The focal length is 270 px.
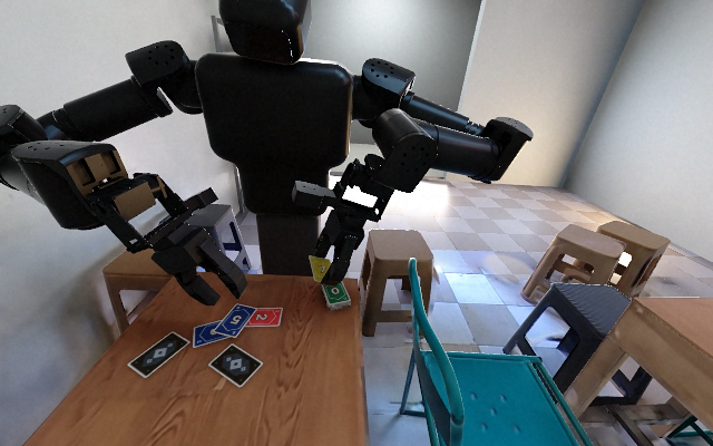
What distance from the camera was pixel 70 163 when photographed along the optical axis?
1.167 feet

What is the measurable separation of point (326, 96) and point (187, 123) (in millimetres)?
1478

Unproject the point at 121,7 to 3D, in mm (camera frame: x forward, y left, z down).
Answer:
(1134, 980, -901)

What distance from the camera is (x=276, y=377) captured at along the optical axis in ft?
1.589

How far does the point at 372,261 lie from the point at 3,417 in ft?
4.138

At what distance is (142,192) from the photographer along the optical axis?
0.408 meters

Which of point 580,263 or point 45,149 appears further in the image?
point 580,263

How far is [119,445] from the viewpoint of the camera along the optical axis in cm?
38.4

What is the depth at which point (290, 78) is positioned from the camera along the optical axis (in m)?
0.553

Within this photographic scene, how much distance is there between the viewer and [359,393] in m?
0.470

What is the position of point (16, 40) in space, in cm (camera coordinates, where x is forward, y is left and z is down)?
(77.6, 97.3, -52.1)

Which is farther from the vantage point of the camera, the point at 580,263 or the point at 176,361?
the point at 580,263

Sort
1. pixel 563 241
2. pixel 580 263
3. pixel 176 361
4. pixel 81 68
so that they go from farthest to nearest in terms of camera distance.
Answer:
pixel 580 263 → pixel 563 241 → pixel 81 68 → pixel 176 361

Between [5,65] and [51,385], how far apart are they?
3.265ft

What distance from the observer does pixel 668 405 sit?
1039mm

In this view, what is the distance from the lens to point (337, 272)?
518 millimetres

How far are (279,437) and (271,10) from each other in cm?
68.2
